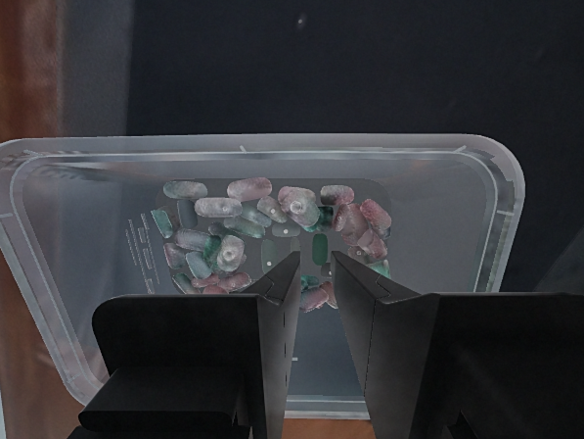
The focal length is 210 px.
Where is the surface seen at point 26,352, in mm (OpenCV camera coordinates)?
(-207, 103, 175)

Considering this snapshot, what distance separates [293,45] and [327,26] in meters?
0.017

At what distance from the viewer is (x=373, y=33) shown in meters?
0.098

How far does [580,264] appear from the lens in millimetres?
123

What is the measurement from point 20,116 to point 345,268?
189 millimetres

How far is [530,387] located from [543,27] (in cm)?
15.1

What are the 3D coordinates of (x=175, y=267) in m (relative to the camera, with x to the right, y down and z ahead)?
(-0.070, 0.028, 0.132)

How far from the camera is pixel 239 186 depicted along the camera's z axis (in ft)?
0.377

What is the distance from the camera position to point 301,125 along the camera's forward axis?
0.112 m

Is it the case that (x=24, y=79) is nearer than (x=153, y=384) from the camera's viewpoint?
No

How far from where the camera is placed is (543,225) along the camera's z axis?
118 millimetres

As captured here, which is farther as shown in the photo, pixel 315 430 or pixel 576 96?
pixel 315 430

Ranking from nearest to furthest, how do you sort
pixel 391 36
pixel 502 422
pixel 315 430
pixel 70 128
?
pixel 502 422, pixel 391 36, pixel 70 128, pixel 315 430

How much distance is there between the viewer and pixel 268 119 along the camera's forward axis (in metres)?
0.112

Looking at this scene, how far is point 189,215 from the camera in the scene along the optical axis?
12.2 centimetres

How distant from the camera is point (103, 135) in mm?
121

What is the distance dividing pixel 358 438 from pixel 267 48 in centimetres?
28.7

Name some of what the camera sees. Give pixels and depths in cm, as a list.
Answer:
- green press-on nail [322, 239]: 12.1 cm
